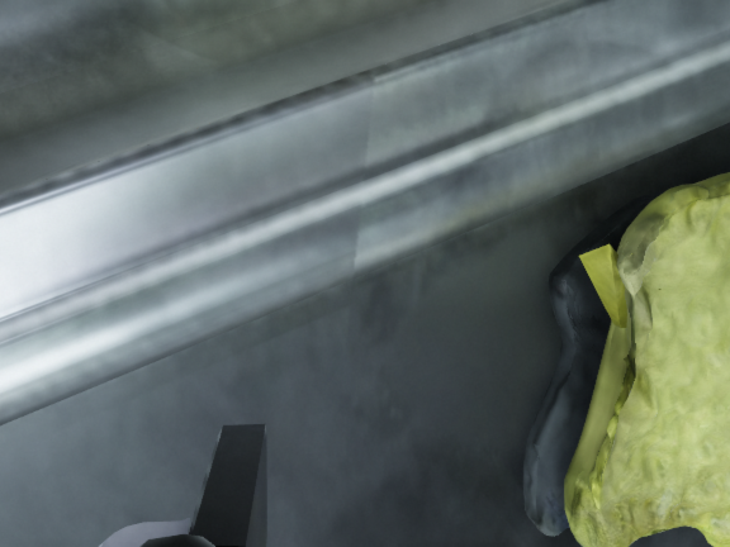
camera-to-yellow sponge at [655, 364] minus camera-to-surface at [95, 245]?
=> 5.3 centimeters.
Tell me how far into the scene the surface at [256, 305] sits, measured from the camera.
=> 21.4 centimeters.
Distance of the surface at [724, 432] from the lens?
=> 26.2 centimeters.
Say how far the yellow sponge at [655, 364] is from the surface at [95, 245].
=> 14.4 centimeters.
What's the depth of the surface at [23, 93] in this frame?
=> 29.0 centimeters.
